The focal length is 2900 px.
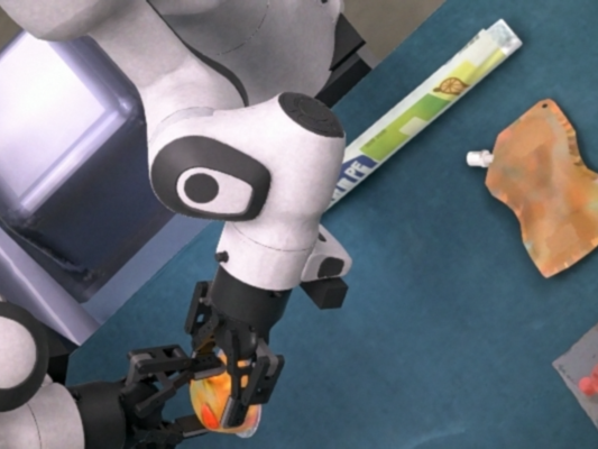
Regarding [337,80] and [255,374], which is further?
[337,80]

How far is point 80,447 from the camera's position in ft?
9.05

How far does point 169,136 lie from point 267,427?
0.46 m

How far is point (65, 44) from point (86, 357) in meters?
0.37

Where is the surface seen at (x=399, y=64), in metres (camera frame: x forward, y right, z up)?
(3.110, 0.108, 0.171)

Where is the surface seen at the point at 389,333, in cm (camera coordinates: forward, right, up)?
(300.3, 9.4, -11.3)

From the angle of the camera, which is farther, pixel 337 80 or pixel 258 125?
pixel 337 80

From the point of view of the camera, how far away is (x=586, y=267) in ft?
9.63

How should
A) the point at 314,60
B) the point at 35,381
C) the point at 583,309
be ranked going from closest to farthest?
the point at 35,381, the point at 583,309, the point at 314,60

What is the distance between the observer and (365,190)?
10.088 ft

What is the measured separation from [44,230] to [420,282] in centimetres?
47.6

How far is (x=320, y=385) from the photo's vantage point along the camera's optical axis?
3017 millimetres

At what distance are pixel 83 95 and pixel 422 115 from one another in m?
0.42

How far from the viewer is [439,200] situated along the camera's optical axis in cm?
303.3

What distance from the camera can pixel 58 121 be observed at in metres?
3.24

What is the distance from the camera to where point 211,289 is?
9.193 ft

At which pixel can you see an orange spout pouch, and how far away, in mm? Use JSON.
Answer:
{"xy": [560, 218], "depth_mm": 2923}

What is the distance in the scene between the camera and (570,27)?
3.04m
